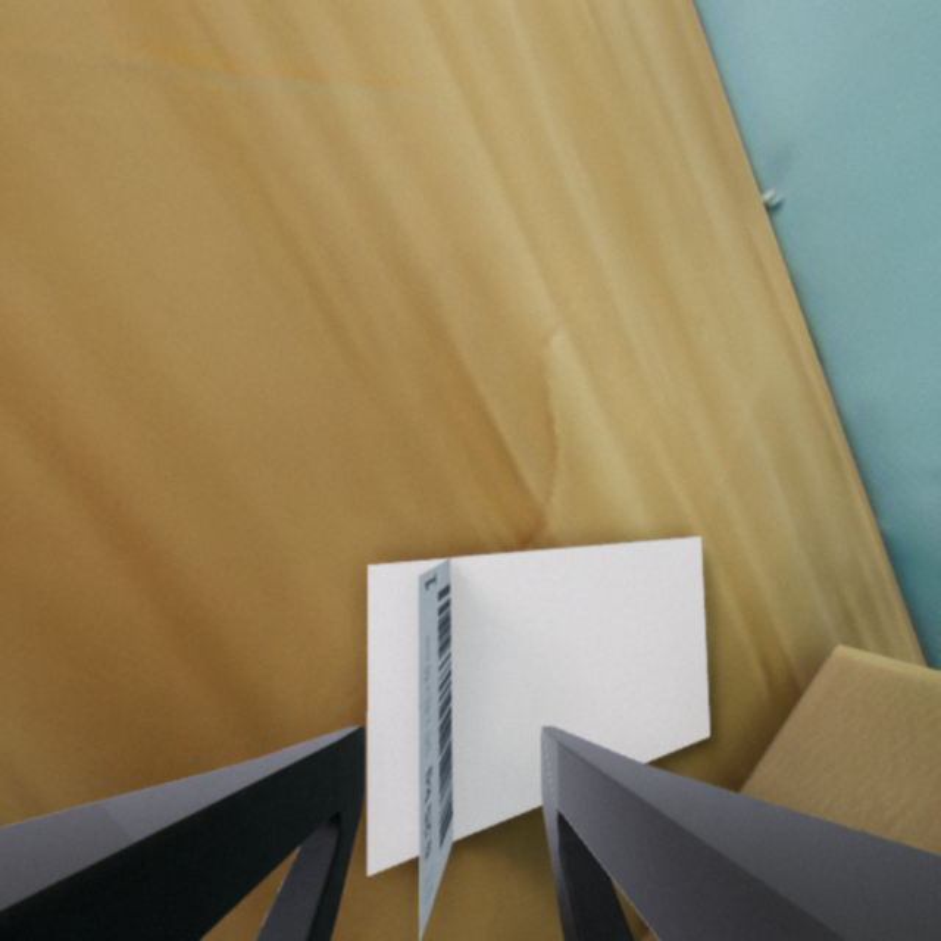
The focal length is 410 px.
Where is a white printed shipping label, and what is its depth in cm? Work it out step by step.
Location: (437, 752)
Opposite edges: (435, 566), (435, 898)
Size in pixels = 898 - 566 = 332 px
Actual size ≈ 7.6 cm
Depth = focal length × actual size / size in pixels = 410 × 7.6 / 332 = 9.4 cm
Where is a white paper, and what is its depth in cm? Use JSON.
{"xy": [574, 650], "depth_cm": 13.1}
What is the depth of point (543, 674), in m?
0.12
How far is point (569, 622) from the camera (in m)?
0.13
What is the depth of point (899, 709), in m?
0.15
